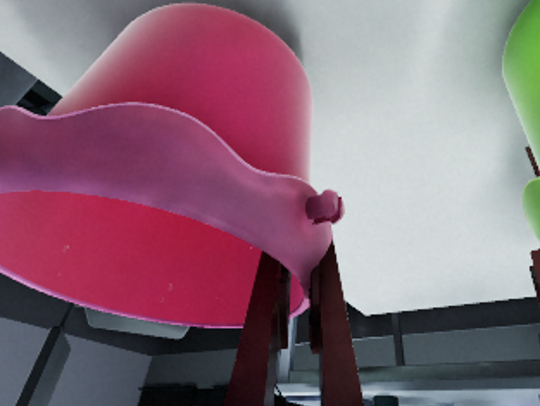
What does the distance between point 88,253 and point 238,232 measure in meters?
0.104

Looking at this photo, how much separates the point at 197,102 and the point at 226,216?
38mm

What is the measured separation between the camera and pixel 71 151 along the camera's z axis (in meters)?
0.080

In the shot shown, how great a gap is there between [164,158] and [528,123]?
137 millimetres

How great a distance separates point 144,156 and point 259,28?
0.273ft

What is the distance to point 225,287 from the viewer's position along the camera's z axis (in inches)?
6.82

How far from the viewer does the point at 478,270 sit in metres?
0.354

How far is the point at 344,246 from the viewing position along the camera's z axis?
338 millimetres

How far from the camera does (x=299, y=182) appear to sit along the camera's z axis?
0.098 meters

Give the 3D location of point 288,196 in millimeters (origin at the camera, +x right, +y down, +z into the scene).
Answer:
(6, -3, 93)

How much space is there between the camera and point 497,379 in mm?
810

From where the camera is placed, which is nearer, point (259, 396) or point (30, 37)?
point (259, 396)

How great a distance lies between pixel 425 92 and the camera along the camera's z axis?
0.580 feet

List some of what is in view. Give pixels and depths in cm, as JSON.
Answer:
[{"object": "pink bucket", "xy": [194, 209], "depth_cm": 8.2}]

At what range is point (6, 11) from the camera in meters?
0.172

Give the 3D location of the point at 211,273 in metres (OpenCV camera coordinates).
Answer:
(-0.025, 0.031, 0.179)
